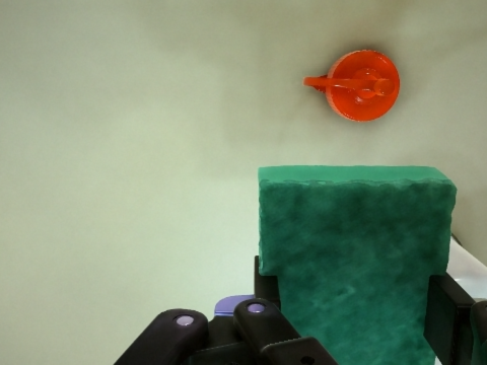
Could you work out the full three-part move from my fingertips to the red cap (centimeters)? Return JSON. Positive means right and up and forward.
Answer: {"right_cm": 3.9, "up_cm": 7.3, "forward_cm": 11.9}
